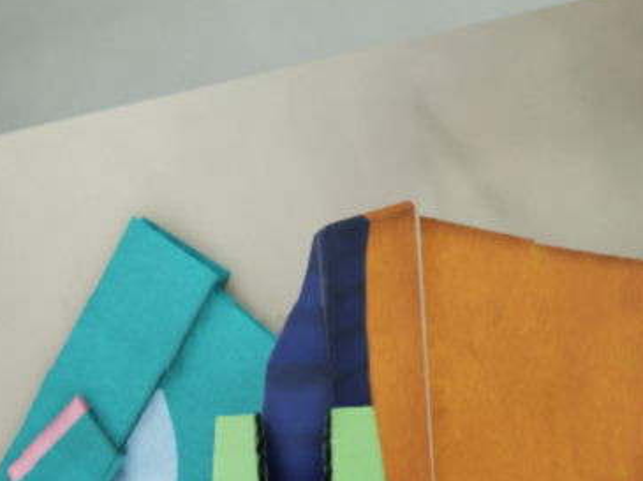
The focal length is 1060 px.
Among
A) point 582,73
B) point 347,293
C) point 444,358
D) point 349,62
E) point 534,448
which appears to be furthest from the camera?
point 349,62

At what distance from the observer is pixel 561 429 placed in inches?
12.80

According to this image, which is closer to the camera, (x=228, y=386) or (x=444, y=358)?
(x=444, y=358)

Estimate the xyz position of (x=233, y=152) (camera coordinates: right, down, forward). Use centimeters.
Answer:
(-6.1, -6.1, 73.0)

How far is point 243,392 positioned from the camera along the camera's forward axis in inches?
27.79

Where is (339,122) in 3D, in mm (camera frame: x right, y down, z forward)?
(11, -77, 694)

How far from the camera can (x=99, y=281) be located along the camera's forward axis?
757 mm

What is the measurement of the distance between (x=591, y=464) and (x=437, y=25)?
129.5cm

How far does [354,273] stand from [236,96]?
1.821 feet

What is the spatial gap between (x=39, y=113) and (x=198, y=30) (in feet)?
1.212

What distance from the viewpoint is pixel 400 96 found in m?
0.675

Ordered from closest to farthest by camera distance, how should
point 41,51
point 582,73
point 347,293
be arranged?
point 347,293 → point 582,73 → point 41,51

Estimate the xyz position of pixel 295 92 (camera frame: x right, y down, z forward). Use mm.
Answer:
(-18, -99, 710)

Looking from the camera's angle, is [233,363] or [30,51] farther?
[30,51]

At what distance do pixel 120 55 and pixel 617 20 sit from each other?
1356mm

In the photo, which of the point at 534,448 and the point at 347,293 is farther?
the point at 534,448

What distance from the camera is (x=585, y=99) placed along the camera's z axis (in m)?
0.623

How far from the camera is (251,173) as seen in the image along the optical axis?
72.3cm

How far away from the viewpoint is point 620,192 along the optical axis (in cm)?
61.2

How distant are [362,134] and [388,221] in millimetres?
484

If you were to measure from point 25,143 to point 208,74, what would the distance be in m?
0.969

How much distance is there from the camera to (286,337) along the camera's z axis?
166mm

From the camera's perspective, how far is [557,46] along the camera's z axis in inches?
24.88
